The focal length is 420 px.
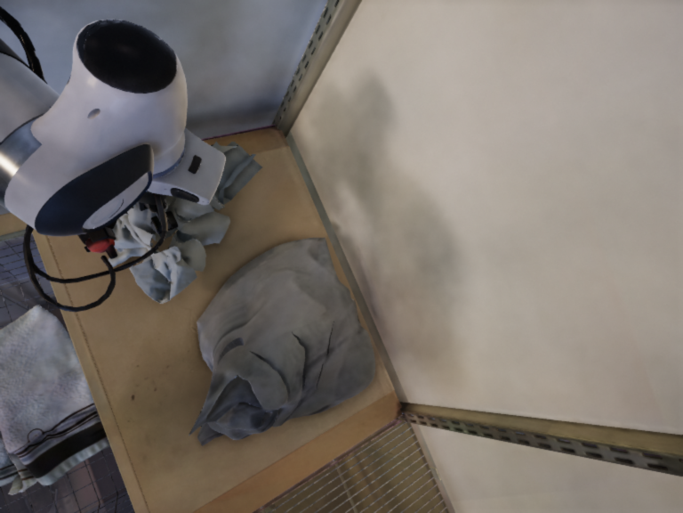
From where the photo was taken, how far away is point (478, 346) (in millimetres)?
587

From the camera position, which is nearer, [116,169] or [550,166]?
[116,169]

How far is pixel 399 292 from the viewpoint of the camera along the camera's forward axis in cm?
71.0

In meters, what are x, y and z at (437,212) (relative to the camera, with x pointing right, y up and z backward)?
(0.130, 0.059, -0.568)

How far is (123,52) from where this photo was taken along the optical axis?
31.5 cm

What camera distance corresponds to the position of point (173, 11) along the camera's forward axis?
1.698 ft

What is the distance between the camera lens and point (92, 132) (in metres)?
0.314

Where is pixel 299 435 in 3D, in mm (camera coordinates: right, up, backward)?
(-70, -294, -694)

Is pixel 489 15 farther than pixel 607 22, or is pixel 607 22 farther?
pixel 489 15

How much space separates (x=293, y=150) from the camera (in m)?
0.874

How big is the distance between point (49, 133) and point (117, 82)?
2.44 inches

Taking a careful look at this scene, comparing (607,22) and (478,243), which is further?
(478,243)

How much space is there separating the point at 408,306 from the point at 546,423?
0.263m

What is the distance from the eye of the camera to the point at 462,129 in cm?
48.7

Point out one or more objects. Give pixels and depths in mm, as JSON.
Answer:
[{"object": "grey cloth", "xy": [275, 311], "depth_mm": 640}]

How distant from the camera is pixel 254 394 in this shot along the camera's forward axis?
1.846 feet

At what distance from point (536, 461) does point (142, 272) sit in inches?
23.60

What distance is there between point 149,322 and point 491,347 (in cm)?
50.3
